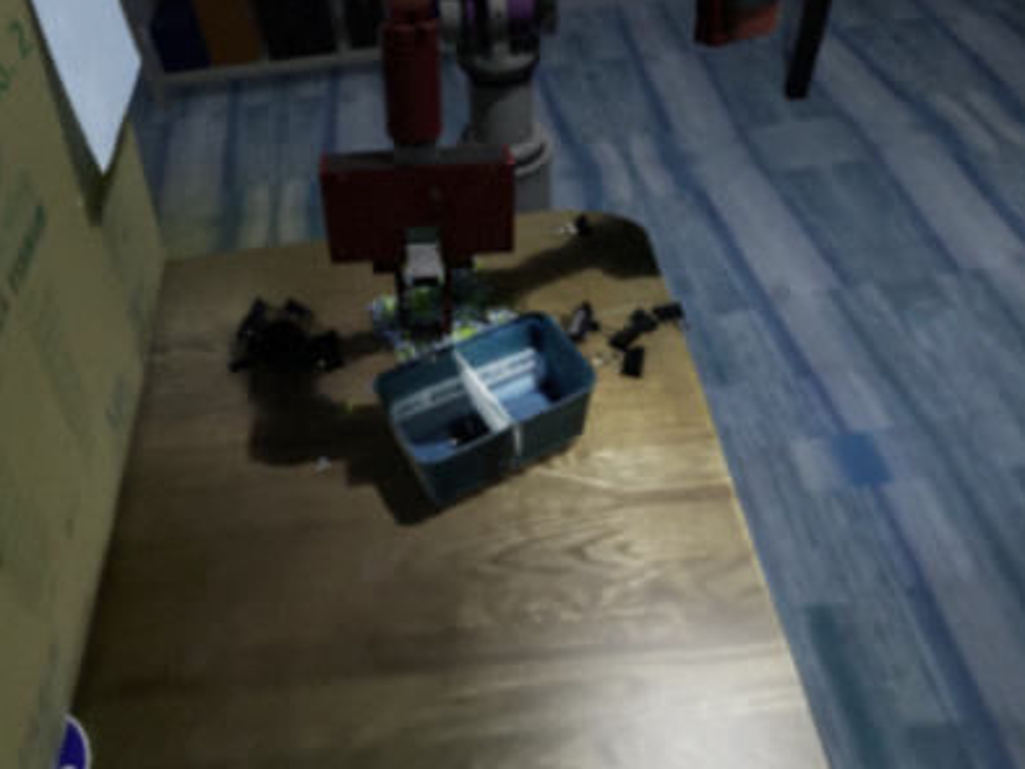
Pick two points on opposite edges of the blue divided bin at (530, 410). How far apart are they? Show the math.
Real span: about 15.0 cm
Opposite edges: (463, 339), (523, 463)
Span in pixels = sqrt((523 - 463)^2 + (463 - 339)^2) = 138 px
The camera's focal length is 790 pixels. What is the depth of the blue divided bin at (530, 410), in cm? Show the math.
Depth = focal length * real span / span in pixels = 790 * 15.0 / 138 = 85.9 cm
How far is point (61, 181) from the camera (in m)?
0.718
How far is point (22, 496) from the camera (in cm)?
62.5
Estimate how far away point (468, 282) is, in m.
1.043
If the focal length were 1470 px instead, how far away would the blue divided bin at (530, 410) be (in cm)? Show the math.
Depth = focal length * real span / span in pixels = 1470 * 15.0 / 138 = 159.8 cm
